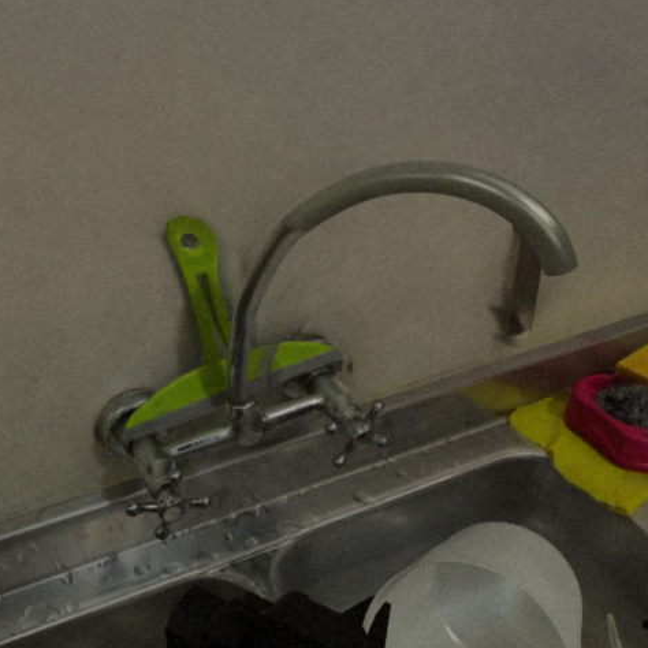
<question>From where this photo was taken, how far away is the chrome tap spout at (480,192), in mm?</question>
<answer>370 millimetres.</answer>
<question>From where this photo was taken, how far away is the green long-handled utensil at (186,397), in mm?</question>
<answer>577 millimetres.</answer>
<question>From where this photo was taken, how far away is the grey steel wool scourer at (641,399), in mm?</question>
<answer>735 millimetres.</answer>
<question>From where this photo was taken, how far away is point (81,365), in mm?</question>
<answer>552 millimetres.</answer>
